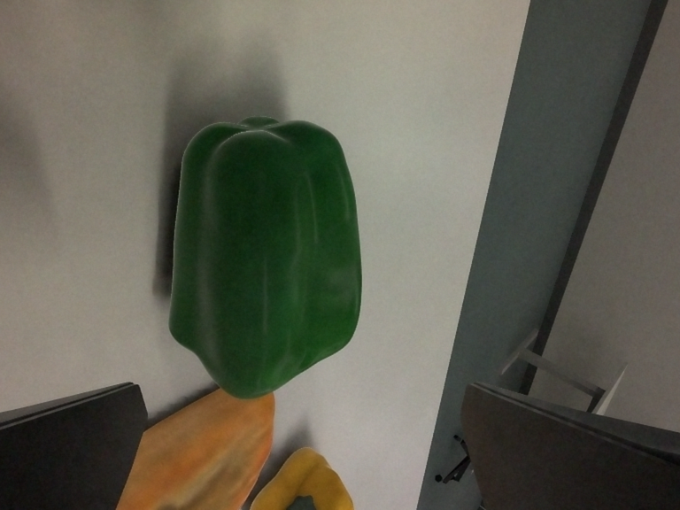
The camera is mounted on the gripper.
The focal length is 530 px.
The camera's distance to the green pepper at <290, 223> comes out to 161 mm.
Seen from the camera, pixel <87, 171> lies at a depth of 166 mm.
Of pixel <94, 67> and pixel <120, 256>, the one nearer the lens is pixel <94, 67>.
The actual distance between pixel <94, 67> and the green pepper at <290, 223> is close to 74 mm.
The depth of pixel <38, 85> is 145 mm.
Relative to the camera, pixel <217, 108> sits at a depth of 194 mm.
Pixel <401, 93> lies at roughly 280 mm from the camera.
